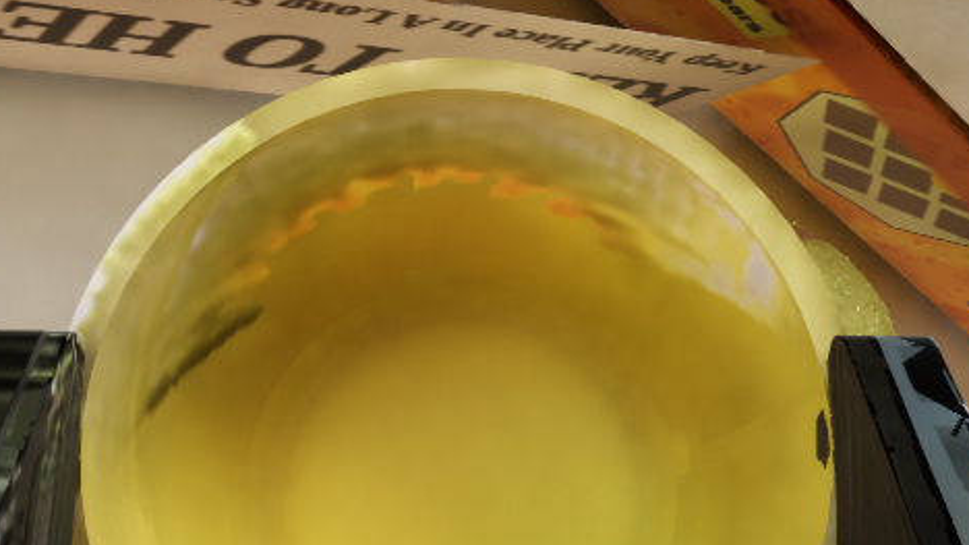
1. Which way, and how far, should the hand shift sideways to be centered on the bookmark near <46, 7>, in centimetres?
left: 5.2 centimetres
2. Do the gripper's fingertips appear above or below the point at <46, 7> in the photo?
below
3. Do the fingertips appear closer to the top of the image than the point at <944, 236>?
no
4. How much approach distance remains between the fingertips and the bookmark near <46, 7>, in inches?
3.0 inches
